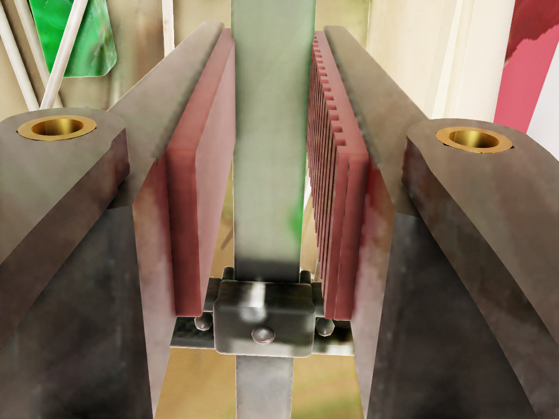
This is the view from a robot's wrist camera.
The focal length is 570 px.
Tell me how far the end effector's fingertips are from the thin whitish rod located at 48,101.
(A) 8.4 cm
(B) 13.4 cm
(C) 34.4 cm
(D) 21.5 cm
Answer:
D
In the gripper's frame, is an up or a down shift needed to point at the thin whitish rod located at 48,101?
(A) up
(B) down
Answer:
B
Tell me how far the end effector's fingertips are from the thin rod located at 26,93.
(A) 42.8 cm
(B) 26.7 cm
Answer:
B
